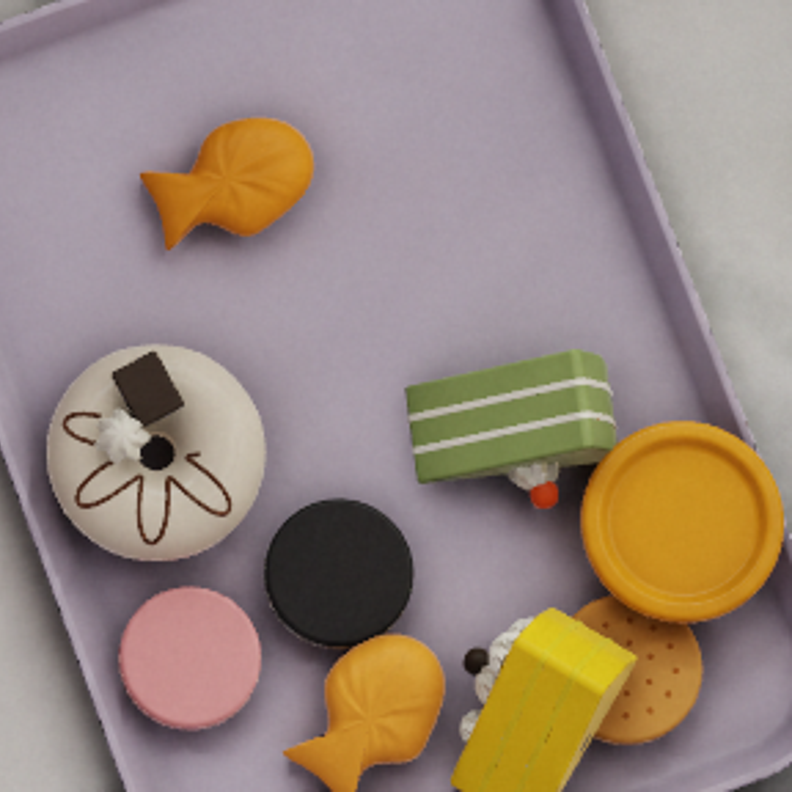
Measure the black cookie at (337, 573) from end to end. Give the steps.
Physical span ≈ 4.8 cm
Opposite edges: (264, 573), (415, 573)
Span in the image = 415 − 264 = 151 px
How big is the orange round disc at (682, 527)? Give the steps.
Physical span ≈ 6.4 cm
Opposite edges: (682, 421), (682, 624)
Span in the image = 624 − 421 = 203 px
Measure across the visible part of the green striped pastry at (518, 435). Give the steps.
Physical span ≈ 6.6 cm
Opposite edges: (413, 455), (612, 419)
Span in the image = √((612 − 413)² + (455 − 419)²) = 202 px
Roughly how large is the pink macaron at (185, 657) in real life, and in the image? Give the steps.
Physical span ≈ 4.5 cm
Opposite edges: (118, 657), (261, 657)
Span in the image = 261 − 118 = 143 px
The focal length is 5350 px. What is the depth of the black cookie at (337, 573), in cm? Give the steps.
Depth = focal length × physical span / span in the image = 5350 × 4.8 / 151 = 170.1 cm
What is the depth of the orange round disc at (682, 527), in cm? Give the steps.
Depth = focal length × physical span / span in the image = 5350 × 6.4 / 203 = 168.7 cm
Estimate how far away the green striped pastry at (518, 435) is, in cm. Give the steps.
Depth = focal length × physical span / span in the image = 5350 × 6.6 / 202 = 174.8 cm
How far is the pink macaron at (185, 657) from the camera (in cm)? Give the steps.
Depth = focal length × physical span / span in the image = 5350 × 4.5 / 143 = 168.4 cm
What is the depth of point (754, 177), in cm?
171.4
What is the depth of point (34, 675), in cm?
169.0
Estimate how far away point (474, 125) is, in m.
1.71
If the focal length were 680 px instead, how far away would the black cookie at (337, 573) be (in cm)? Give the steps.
Depth = focal length × physical span / span in the image = 680 × 4.8 / 151 = 21.6 cm
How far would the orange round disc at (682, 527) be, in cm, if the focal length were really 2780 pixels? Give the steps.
Depth = focal length × physical span / span in the image = 2780 × 6.4 / 203 = 87.6 cm
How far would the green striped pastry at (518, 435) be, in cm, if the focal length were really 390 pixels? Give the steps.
Depth = focal length × physical span / span in the image = 390 × 6.6 / 202 = 12.7 cm
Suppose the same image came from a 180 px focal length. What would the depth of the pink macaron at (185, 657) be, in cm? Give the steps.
Depth = focal length × physical span / span in the image = 180 × 4.5 / 143 = 5.7 cm
